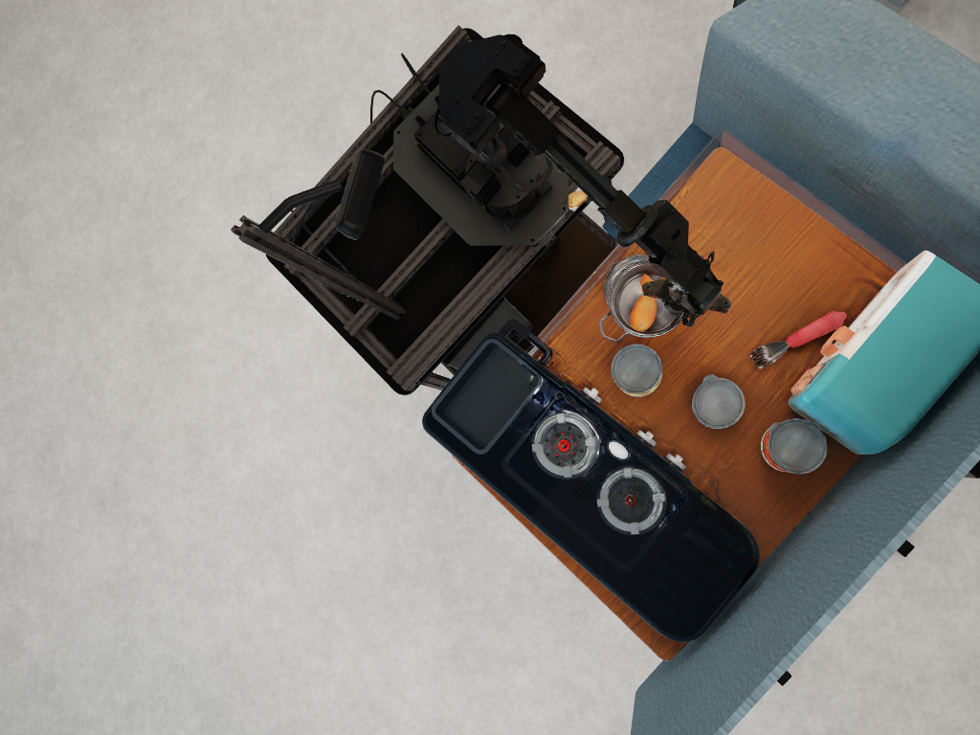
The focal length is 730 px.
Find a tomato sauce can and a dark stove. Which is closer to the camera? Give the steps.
Tomato sauce can: pixel (803, 449), depth ≈ 87.8 cm
Dark stove: pixel (512, 391), depth ≈ 103.7 cm
Comparison: 87.8 < 103.7
Closer: tomato sauce can
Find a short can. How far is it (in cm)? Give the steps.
Position in the image: (723, 405)
Edges: (694, 391), (742, 415)
Apparent span = √((742 - 694)² + (415 - 391)²) = 54 px
Actual span ≈ 6.6 cm
Distance from the camera = focal length × actual span / apparent span = 730 × 6.6 / 54 = 89.2 cm
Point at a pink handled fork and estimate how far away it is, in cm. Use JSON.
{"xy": [803, 337], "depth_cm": 94.9}
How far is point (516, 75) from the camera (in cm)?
66.0
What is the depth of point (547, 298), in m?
1.584
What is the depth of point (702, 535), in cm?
92.5
